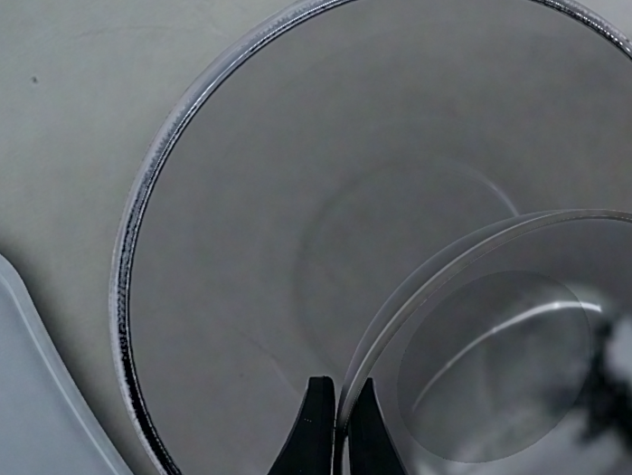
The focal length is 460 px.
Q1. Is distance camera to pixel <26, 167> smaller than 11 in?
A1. yes

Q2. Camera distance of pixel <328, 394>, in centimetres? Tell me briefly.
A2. In camera coordinates, pixel <328, 394> has a depth of 11.5 cm.

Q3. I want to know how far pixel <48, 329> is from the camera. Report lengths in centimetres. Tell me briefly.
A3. The camera sees pixel <48, 329> at a depth of 19.5 cm.

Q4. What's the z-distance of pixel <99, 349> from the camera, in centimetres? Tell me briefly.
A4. The depth of pixel <99, 349> is 19.7 cm.

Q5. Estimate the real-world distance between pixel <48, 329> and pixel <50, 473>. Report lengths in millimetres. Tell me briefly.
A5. Between pixel <48, 329> and pixel <50, 473>, the distance is 86 mm.

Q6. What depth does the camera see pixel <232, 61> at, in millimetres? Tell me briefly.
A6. Pixel <232, 61> has a depth from the camera of 111 mm.

